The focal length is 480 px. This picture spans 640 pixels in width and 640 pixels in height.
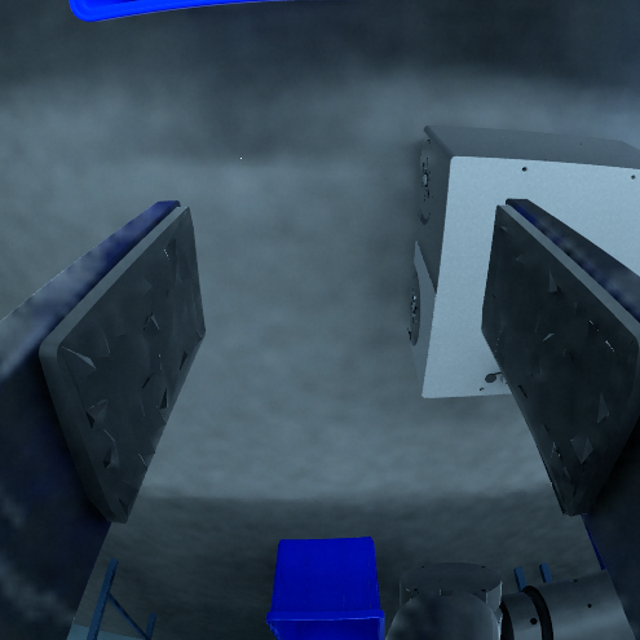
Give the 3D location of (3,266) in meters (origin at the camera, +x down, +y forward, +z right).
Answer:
(-0.143, 1.306, -1.013)

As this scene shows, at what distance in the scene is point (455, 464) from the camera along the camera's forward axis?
175.3cm

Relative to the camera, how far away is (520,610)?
326 millimetres

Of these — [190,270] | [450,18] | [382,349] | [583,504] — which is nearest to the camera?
[583,504]

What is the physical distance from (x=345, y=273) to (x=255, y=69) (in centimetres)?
58.0

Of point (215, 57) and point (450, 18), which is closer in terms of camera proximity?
point (450, 18)

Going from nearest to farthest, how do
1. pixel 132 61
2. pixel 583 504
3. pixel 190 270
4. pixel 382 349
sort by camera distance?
pixel 583 504 < pixel 190 270 < pixel 132 61 < pixel 382 349

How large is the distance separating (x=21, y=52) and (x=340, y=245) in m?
1.008

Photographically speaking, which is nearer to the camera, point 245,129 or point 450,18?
point 450,18

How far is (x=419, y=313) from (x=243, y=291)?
490 millimetres

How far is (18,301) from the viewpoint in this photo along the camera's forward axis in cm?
137.9

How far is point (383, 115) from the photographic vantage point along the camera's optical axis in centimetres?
104.7

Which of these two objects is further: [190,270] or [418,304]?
[418,304]

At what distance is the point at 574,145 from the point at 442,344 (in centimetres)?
53.1

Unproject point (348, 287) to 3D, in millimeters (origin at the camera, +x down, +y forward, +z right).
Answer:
(-88, 1315, 78)

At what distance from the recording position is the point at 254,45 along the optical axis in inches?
37.74

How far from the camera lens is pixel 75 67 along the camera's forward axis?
3.199 ft

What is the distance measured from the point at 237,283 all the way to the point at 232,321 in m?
0.129

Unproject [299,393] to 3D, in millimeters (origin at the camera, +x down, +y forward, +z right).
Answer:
(238, 1543, -67)

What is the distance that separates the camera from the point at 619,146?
928 millimetres

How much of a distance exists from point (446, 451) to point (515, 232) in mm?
1773

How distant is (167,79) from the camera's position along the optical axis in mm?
1002

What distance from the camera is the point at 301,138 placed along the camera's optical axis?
42.70 inches
